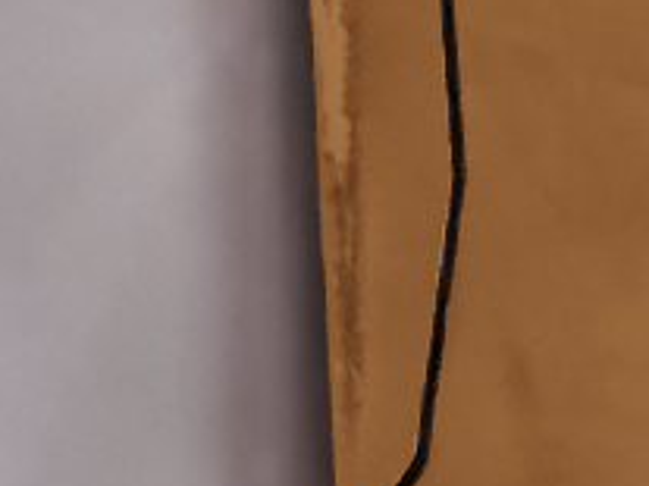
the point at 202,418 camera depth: 19.6 centimeters.
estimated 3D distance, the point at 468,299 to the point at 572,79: 3.9 centimeters.
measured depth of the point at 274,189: 18.7 centimeters.
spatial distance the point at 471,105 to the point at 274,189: 3.8 centimeters.
